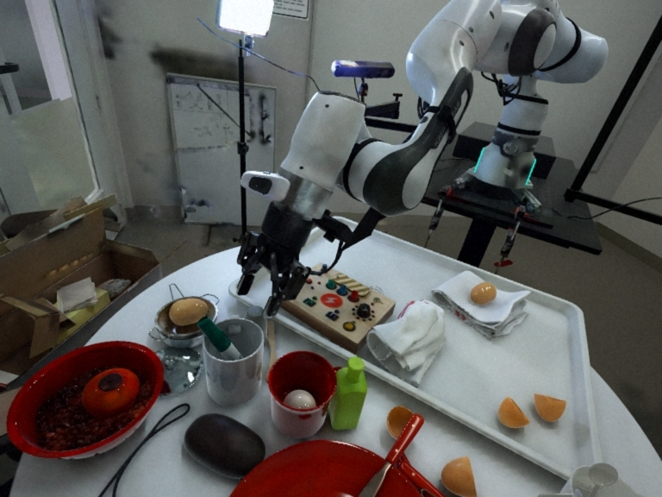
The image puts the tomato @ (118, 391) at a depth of forty-three centimetres.
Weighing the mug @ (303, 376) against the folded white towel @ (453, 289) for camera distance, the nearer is the mug.
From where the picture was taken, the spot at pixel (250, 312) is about fifty-six centimetres away.
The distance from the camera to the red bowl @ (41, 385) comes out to forty-four centimetres.
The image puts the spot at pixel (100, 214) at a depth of ninety-two centimetres.
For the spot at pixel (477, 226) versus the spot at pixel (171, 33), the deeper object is the spot at pixel (171, 33).
